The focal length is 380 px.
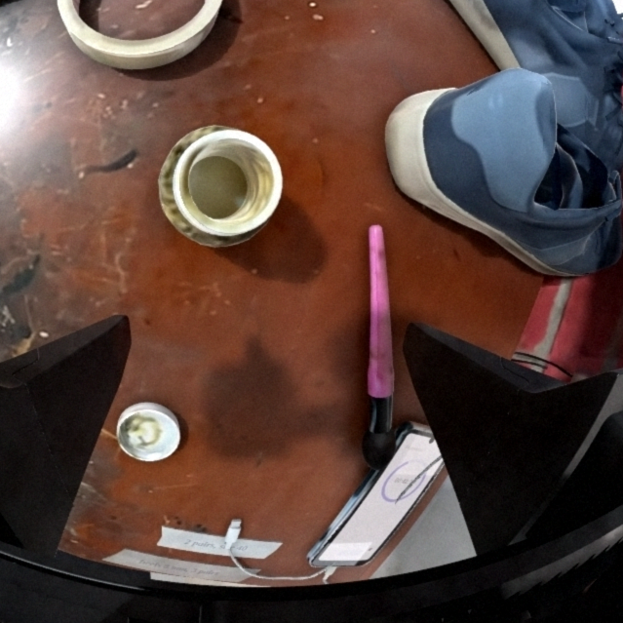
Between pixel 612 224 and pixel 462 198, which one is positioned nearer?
pixel 462 198

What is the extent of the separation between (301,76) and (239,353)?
17.5cm

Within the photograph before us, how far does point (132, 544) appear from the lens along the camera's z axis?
0.785ft

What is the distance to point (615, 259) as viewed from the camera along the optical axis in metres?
0.282

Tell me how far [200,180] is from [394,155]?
128 mm

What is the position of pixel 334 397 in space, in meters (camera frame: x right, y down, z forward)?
(0.018, 0.061, 0.266)

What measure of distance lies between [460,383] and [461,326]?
22.7 centimetres

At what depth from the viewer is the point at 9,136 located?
0.141m

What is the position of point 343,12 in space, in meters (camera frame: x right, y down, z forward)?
(0.030, -0.195, 0.195)

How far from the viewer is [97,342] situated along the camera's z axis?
8.2 centimetres

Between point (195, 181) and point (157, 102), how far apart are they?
0.073 m

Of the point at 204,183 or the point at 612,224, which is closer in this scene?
the point at 204,183

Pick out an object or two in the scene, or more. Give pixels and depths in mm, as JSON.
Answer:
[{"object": "white jar lid", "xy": [144, 442], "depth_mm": 218}, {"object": "blue sneaker", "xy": [480, 150], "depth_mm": 165}]

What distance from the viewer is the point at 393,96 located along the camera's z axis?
0.225 m

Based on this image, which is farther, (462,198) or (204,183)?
(462,198)

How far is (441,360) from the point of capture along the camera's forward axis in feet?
0.321

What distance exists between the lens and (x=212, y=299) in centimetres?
21.3

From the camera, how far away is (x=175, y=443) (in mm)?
219
